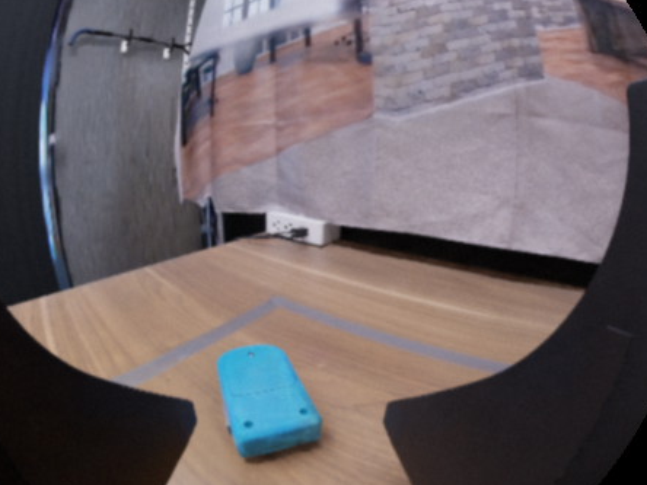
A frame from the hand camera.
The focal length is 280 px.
<question>Identify whether the spot at pixel (343, 430) is left or right of the gripper in the image.</question>
<answer>Right.</answer>
<question>Is the closest approach of the TCP's axis to the turquoise handheld gadget within 2 centimetres? True or false?</question>
<answer>False.</answer>
<question>Teleop check — nudging the hand 2 centimetres forward, would it still be short of the turquoise handheld gadget? True or false?</question>
<answer>True.</answer>
